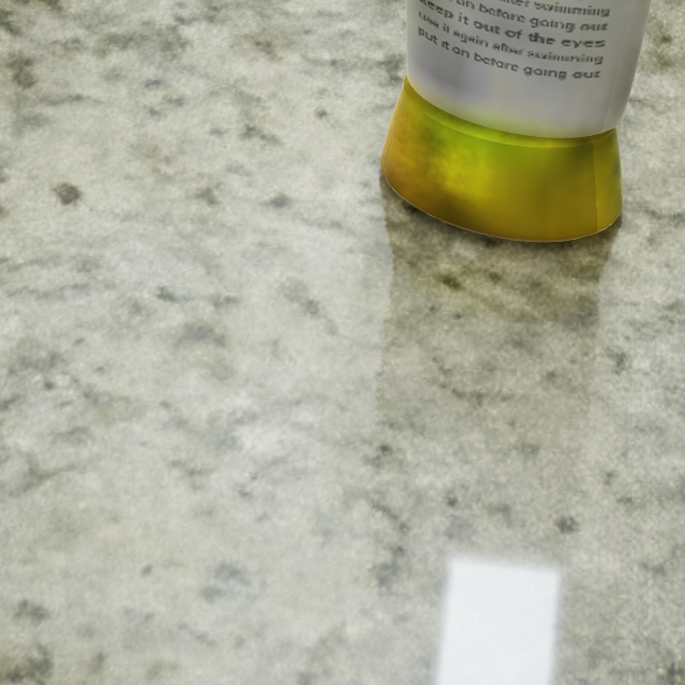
Can you tell how far the surface at [607, 459] is from the camera? Report lengths in centimeters. Digits only.
49.4
What depth does the camera see the surface at [198, 223] at? Report lengths in centimeters. Digits only.
53.7
the depth at the surface at [46, 268]? Report lengths in centimeters. Digits only.
52.6
For my depth test, please say which of the surface at [484, 536] and the surface at [289, 57] is the farther object.
surface at [289, 57]
